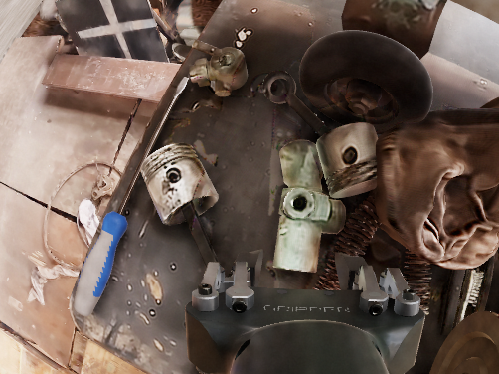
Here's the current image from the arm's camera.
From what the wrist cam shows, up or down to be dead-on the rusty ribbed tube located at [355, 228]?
up
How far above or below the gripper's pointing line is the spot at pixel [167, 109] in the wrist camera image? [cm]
up: 11
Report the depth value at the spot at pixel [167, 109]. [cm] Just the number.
31
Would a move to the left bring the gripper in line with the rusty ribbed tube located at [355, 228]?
no
